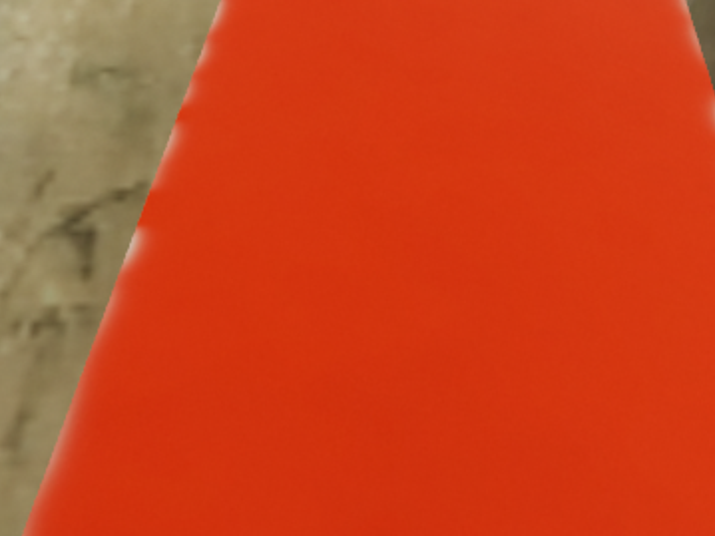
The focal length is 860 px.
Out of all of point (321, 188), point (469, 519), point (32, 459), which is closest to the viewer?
point (469, 519)

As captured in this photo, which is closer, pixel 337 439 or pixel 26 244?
pixel 337 439

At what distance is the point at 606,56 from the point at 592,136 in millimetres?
15

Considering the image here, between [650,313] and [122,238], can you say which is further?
[122,238]

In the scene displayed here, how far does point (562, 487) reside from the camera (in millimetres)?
63

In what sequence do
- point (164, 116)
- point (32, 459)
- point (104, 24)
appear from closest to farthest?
point (32, 459) → point (164, 116) → point (104, 24)

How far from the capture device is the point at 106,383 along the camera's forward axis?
72 mm

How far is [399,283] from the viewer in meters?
0.08

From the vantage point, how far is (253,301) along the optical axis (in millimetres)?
77

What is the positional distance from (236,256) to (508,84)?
1.49 inches

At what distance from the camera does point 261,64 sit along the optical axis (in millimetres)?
102

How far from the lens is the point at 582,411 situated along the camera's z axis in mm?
67

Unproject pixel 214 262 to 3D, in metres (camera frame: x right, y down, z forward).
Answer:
(-0.013, -0.001, 0.080)

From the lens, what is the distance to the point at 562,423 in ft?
0.22

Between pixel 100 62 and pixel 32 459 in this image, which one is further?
pixel 100 62

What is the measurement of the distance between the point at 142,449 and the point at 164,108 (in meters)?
0.25

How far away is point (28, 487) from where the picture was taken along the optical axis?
23.1 centimetres

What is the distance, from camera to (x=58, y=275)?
264 mm

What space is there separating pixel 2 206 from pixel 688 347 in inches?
9.86

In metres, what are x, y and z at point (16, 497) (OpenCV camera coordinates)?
(-0.091, 0.061, 0.230)

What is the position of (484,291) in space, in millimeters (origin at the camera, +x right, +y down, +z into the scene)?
(11, 2, 76)

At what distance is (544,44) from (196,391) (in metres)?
0.06

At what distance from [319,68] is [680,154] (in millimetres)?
41
